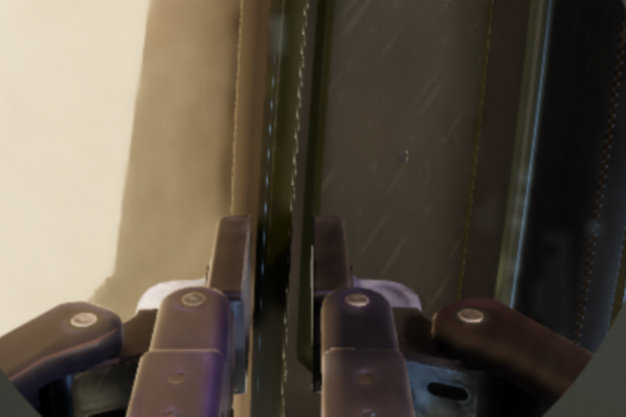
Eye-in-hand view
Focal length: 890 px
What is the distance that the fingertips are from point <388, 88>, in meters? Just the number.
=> 0.073
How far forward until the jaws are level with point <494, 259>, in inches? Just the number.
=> 3.7
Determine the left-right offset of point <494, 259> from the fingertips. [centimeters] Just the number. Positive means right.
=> +7.1
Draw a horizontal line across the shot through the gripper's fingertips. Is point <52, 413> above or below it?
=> below
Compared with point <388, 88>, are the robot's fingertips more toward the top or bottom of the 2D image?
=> bottom
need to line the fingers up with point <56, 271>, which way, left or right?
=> left
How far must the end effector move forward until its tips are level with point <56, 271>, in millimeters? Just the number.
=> 12
